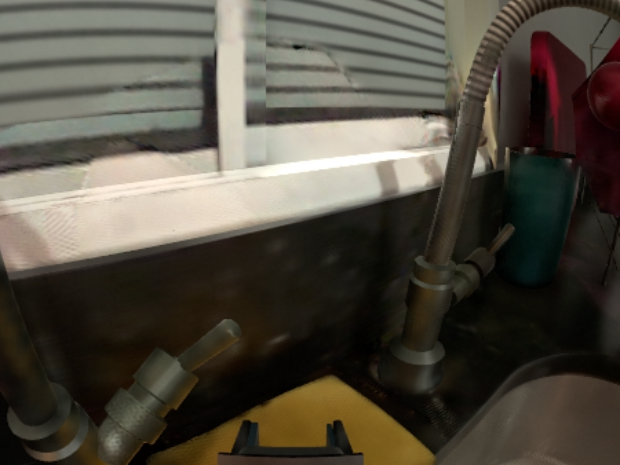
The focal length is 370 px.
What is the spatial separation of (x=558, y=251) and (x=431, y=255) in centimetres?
22.3

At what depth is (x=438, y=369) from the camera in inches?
9.24

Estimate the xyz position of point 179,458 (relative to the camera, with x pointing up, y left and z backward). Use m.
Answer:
(-0.117, 0.063, -0.158)

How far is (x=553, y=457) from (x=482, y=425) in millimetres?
139

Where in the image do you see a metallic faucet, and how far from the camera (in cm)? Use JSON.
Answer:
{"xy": [440, 289], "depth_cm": 21.6}

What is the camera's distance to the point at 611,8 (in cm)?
14.5

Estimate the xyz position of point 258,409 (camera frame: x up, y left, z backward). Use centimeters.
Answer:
(-10.1, 2.8, -19.4)

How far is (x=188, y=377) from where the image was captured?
0.434ft

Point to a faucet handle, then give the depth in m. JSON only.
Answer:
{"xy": [157, 385], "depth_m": 0.124}

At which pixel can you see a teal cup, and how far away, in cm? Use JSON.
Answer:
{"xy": [542, 189], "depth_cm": 31.3}

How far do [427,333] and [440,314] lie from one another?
0.016m

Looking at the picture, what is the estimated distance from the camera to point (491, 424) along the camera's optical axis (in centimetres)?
24.9

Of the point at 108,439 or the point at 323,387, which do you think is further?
the point at 323,387

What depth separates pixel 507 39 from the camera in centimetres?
17.7

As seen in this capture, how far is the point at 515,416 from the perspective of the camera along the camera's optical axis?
0.872 feet

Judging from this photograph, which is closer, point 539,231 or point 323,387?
point 323,387

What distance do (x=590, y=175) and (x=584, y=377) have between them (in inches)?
7.49

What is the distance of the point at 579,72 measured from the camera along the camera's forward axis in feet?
1.559

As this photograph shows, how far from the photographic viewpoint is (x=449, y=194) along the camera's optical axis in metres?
0.211
